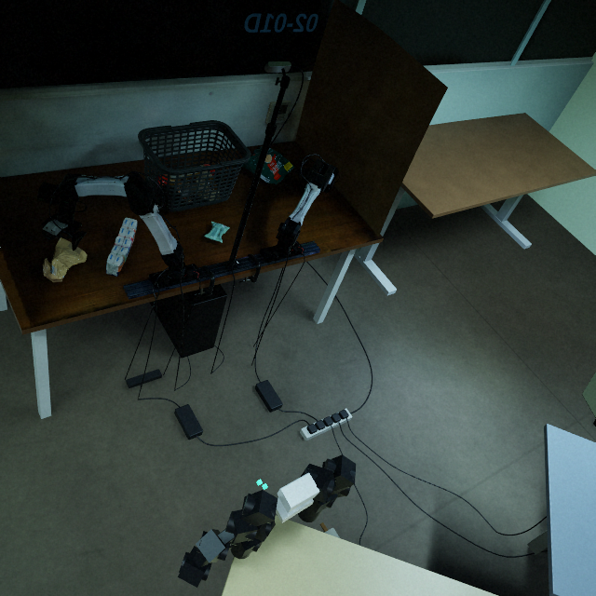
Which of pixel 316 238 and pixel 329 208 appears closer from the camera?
pixel 316 238

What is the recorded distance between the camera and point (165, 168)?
7.922 feet

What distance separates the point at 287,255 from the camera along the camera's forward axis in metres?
2.613

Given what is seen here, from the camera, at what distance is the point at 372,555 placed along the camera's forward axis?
1880 mm

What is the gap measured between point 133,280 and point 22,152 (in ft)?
2.465

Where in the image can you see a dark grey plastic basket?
(176, 199)

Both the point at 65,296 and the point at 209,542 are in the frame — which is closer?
the point at 209,542

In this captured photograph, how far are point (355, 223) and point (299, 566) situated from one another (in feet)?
5.475

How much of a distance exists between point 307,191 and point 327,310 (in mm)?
976

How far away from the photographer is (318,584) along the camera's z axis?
70.03 inches

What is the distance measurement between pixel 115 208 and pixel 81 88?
49.9 centimetres

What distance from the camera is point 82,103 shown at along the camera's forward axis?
8.132ft

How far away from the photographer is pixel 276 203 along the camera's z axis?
290.2 centimetres

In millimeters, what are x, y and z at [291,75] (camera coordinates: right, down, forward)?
(-30, -1105, 2994)

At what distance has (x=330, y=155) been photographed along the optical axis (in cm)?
307.5

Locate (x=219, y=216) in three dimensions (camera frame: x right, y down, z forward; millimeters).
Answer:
(-357, -370, 2731)

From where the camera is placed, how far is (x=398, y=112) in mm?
2593

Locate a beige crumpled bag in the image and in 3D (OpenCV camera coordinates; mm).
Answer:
(60, 266), at (-889, -116, 2246)
